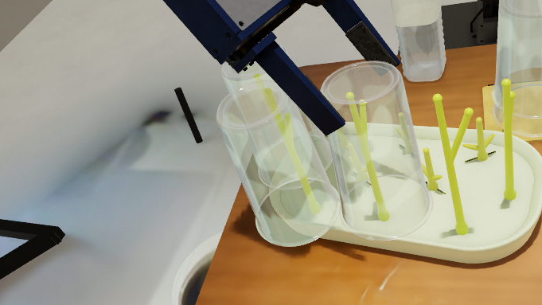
relative depth the clear plastic bottle seen at (414, 44) wrt the clear plastic cup seen at (394, 166) (mm) ... 241
relative depth point (435, 188) wrt point (242, 68) (mm) ... 138
point (177, 303)–the clear plastic cup seen at (394, 166) distance (mm) ... 699
farther object (point (220, 56) | point (177, 303)) ... point (177, 303)
depth of point (494, 200) (mm) ... 546
estimated depth of point (509, 220) (mm) ... 525
dist point (494, 200) to the clear plastic bottle seen at (414, 44) (mm) ... 258
